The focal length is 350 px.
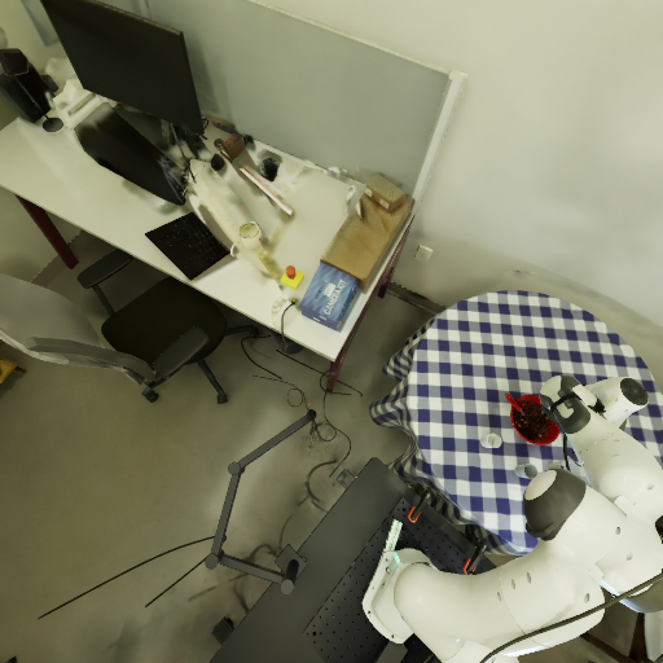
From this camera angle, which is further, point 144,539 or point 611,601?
point 144,539

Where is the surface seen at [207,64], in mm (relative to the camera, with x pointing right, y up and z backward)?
(-494, 1068, -1380)

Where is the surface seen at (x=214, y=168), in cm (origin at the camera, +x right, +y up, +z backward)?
(-52.1, 72.2, -153.6)

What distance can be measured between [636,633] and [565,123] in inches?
73.40

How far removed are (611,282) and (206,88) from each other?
1.854 m

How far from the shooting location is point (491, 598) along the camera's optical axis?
55.5cm

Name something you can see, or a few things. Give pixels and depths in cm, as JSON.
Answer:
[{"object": "desk chair", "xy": [184, 314], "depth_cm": 163.1}, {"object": "black flat panel", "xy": [139, 161], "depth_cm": 156.0}, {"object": "screen", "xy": [152, 70], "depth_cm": 126.3}, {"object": "keyboard", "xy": [171, 237], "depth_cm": 140.4}, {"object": "mug", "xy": [253, 233], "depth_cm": 142.8}]

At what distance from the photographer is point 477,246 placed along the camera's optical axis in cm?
154.2

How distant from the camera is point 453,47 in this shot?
0.968 metres

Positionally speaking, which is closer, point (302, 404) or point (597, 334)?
point (597, 334)

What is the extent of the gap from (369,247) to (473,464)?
84.9 centimetres

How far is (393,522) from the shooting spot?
103.9 centimetres

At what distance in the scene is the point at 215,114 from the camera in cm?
159.7

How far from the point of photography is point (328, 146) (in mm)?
1439

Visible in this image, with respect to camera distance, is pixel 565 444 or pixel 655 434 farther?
pixel 655 434

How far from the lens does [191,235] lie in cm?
141.5

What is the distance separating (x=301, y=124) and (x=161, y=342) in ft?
3.664

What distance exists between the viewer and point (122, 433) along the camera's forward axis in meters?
1.849
